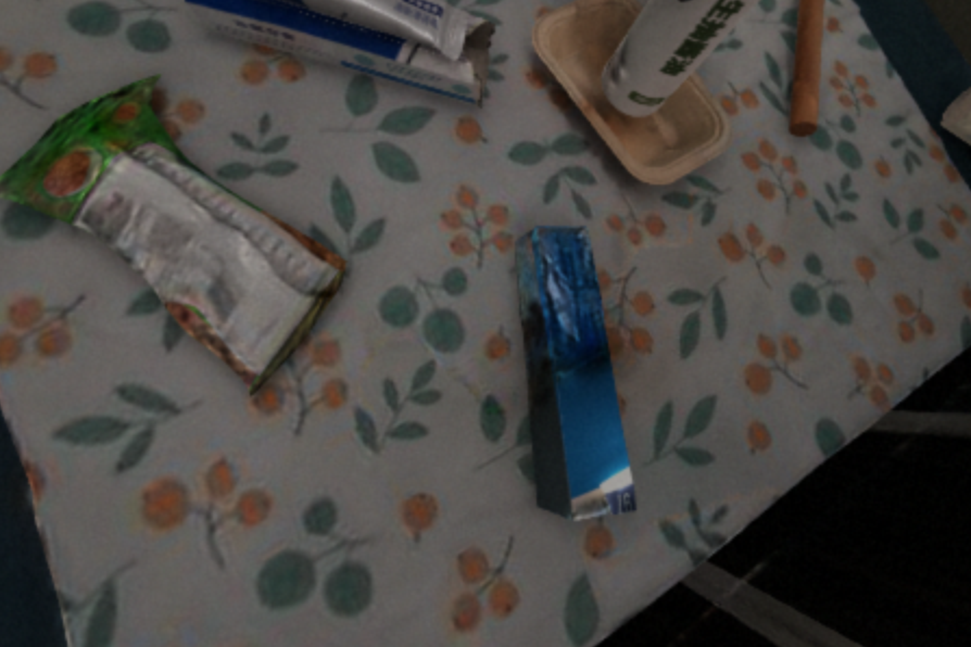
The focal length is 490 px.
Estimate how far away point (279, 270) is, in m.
0.341
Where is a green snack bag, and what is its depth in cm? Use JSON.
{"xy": [179, 233], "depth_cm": 32.3}
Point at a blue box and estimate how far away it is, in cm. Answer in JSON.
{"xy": [568, 322], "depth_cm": 35.0}
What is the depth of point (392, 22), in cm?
35.7
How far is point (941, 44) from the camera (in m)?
0.625
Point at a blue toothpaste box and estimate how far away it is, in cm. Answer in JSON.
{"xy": [455, 79], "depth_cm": 39.2}
